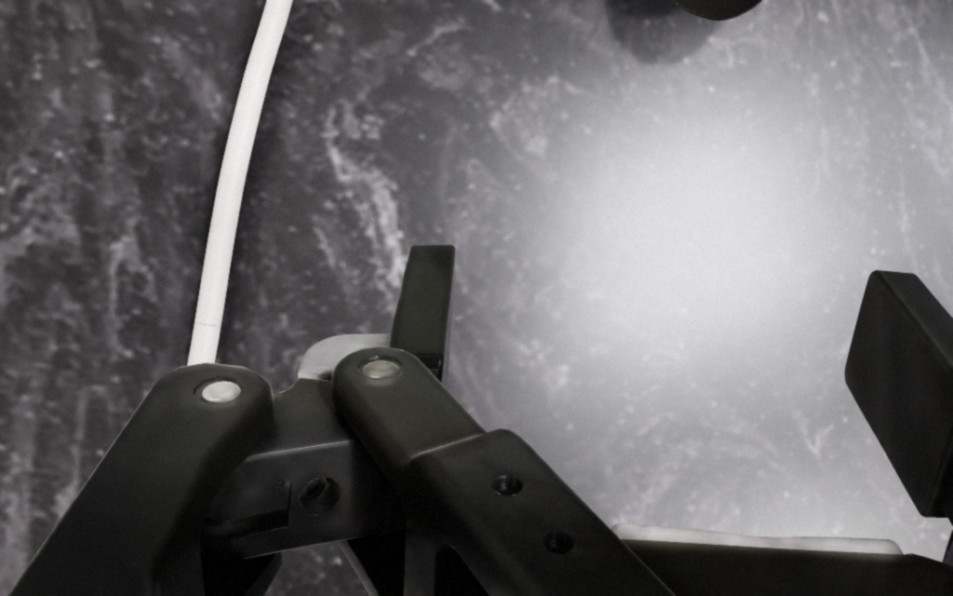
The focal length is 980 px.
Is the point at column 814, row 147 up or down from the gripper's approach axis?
down
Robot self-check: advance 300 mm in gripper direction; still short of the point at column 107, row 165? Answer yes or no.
No
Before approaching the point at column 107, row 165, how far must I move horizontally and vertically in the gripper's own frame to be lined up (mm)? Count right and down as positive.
-158, 36
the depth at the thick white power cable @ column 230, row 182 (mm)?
321
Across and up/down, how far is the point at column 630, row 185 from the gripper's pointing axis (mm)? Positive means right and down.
21, 47
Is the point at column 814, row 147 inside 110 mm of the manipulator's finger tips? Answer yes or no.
No
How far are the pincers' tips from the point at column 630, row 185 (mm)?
180
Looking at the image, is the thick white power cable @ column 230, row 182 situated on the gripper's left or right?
left
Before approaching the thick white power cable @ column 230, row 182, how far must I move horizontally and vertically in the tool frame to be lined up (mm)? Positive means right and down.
-113, 37
